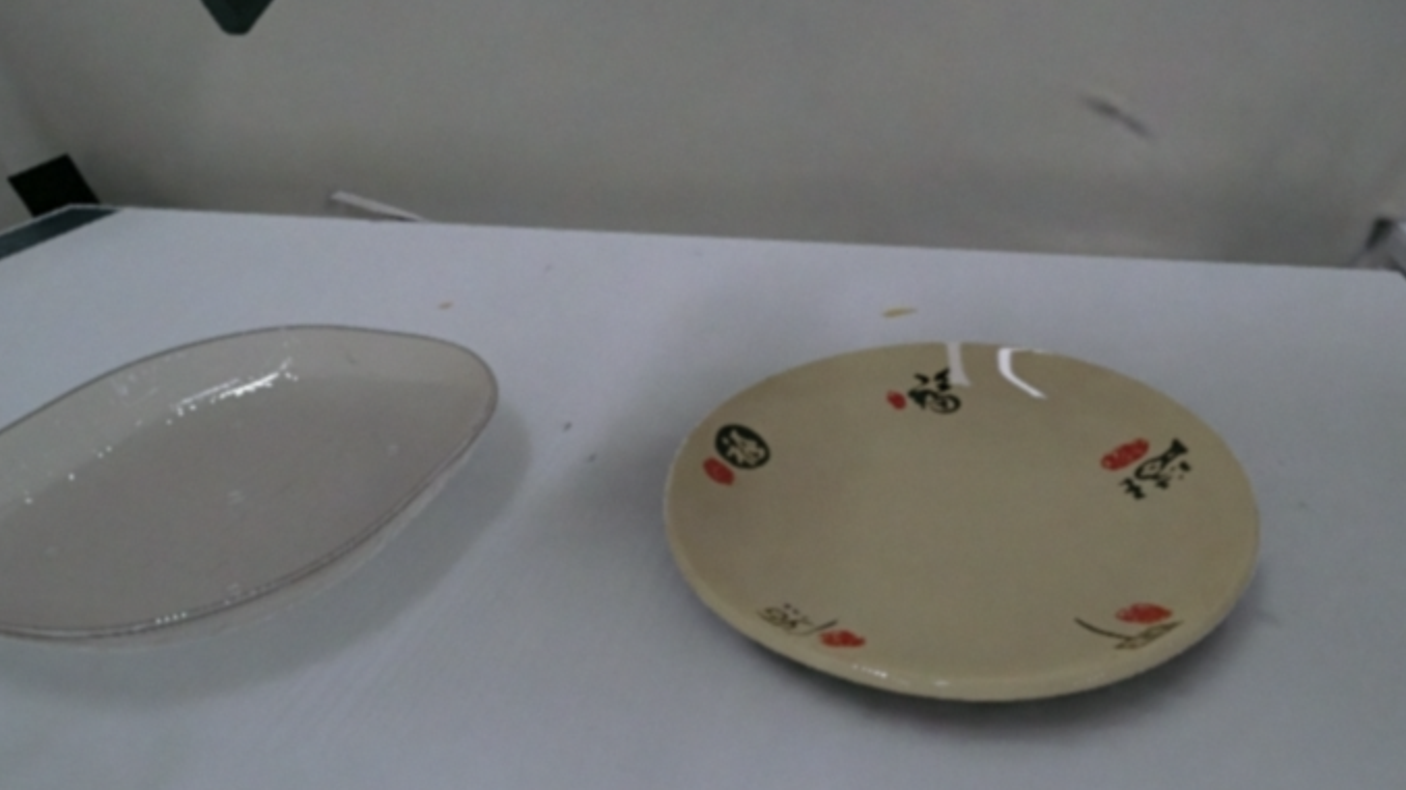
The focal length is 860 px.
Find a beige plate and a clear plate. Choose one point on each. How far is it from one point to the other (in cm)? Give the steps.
Beige plate: at (952, 459), depth ~ 26.5 cm
Clear plate: at (287, 500), depth ~ 25.6 cm
Offset across the image ~ 20.0 cm
Depth offset = 26.5 - 25.6 = 0.9 cm
Straight-line distance = sqrt(offset across the image**2 + depth offset**2) = sqrt(20.0**2 + 0.9**2) = 20.0 cm
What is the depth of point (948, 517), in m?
0.242
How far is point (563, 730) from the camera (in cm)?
19.0
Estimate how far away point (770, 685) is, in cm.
19.9
